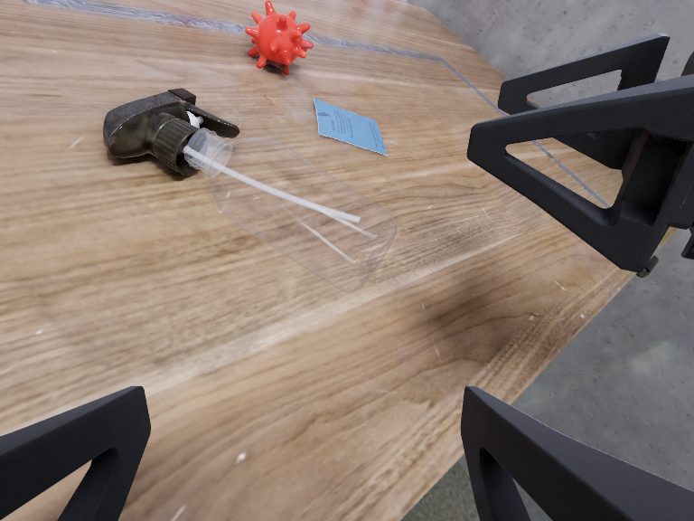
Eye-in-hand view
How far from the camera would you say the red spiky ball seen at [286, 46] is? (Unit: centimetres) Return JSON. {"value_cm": 43.1}
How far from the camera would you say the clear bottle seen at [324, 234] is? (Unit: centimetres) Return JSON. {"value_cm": 24.8}
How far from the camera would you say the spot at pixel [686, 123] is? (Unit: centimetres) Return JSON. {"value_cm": 12.9}
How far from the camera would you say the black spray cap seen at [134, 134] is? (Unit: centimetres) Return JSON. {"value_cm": 26.4}
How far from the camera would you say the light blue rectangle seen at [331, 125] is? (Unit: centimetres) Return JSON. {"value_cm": 42.8}
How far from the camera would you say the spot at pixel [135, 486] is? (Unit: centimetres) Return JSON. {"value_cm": 16.9}
